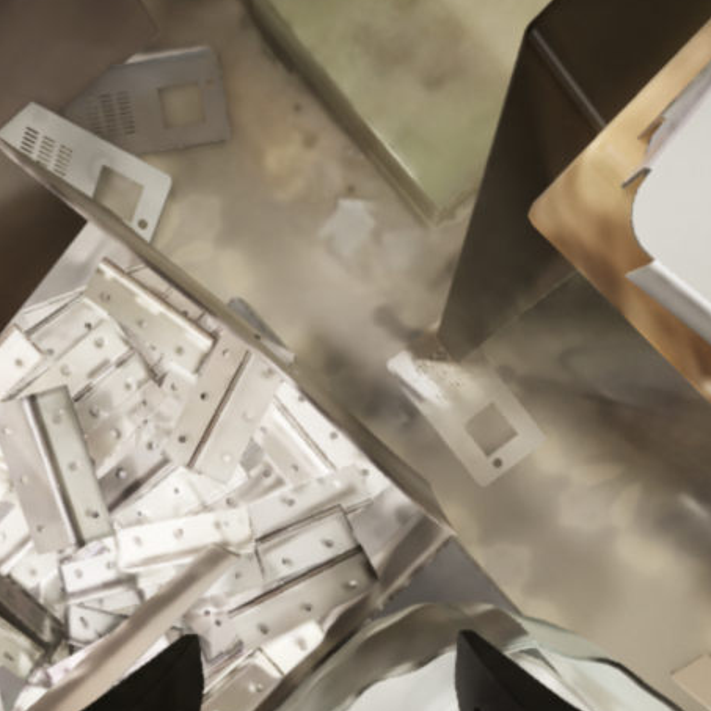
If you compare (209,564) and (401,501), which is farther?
(401,501)

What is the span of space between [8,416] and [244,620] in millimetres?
143

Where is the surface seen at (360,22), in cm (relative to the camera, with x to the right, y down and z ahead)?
(0.1, -47.0, 87.7)

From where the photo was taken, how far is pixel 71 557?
0.267 meters

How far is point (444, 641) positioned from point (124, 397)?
191mm

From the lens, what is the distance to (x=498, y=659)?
0.267 ft

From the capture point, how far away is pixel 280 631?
0.735 ft

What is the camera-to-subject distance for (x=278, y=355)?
25.2cm

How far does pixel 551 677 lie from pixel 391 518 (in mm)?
110

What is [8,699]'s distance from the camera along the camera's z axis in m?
0.271

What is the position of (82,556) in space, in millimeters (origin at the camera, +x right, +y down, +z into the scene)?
(-154, 114, 267)

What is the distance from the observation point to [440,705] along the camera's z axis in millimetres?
232

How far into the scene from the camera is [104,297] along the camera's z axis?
0.875 ft

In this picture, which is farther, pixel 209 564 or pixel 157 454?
pixel 157 454

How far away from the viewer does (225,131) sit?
3.148ft

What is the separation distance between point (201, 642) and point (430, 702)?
13.3 cm
